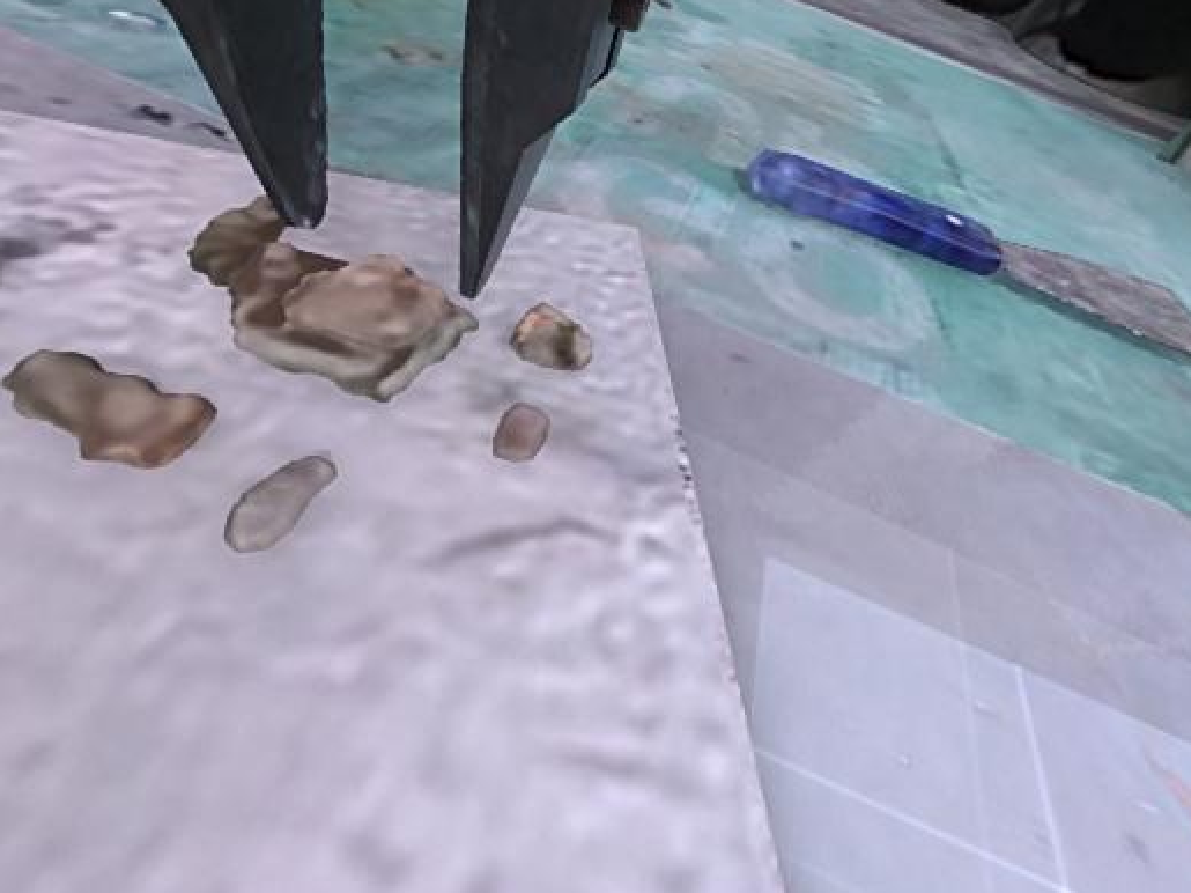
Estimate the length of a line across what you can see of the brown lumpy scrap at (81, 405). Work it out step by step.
True size ≈ 3.2 cm
Edge pixels: (2, 378), (191, 444)
Size in pixels = √((191 - 2)² + (444 - 378)²) = 200 px
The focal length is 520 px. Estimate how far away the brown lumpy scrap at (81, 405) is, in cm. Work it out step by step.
Distance from the camera = focal length × true size / size in pixels = 520 × 3.2 / 200 = 8.3 cm
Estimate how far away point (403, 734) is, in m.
0.068
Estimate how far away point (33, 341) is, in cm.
9.0
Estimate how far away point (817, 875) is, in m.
0.075
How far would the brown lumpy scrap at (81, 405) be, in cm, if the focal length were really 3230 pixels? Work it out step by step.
Distance from the camera = focal length × true size / size in pixels = 3230 × 3.2 / 200 = 51.7 cm
